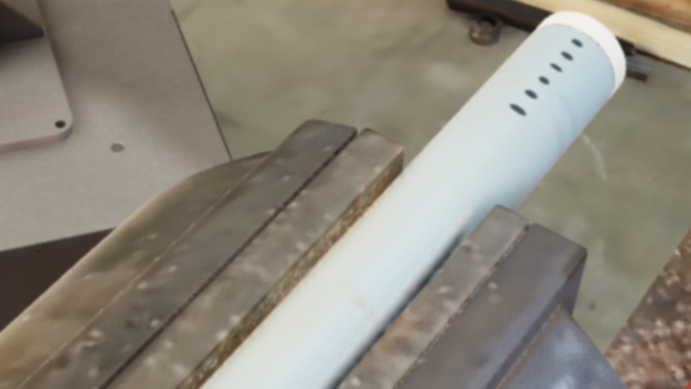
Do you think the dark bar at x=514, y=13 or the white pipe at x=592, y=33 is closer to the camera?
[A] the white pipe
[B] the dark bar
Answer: A
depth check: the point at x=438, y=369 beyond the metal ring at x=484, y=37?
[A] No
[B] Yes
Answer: A
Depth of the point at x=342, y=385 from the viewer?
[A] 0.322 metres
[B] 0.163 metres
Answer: A
